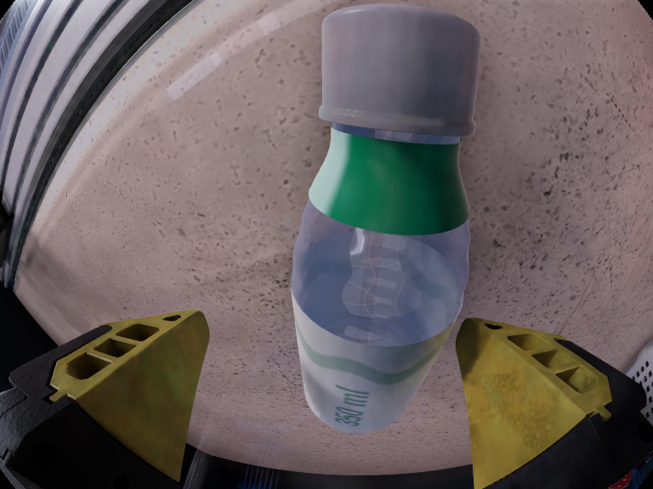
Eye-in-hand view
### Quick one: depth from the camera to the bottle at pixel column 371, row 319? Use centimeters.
6.3 cm.

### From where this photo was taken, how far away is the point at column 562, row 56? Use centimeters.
5.7 cm.

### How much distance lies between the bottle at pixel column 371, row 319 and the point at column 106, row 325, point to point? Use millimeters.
81 mm.

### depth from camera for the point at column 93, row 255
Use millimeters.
152 mm.

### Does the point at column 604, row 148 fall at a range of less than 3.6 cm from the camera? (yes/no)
No.

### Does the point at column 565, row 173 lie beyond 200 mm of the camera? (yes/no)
No.

